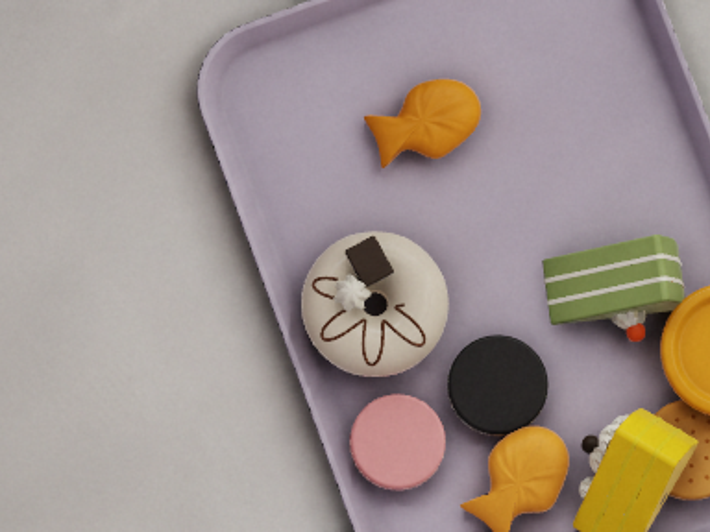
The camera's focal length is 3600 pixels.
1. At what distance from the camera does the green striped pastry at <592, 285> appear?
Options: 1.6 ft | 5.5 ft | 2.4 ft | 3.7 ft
5.5 ft
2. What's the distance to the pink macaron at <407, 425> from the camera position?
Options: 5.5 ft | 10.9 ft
5.5 ft
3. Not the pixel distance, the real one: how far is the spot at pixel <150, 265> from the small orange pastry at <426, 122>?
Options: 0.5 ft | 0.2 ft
0.5 ft
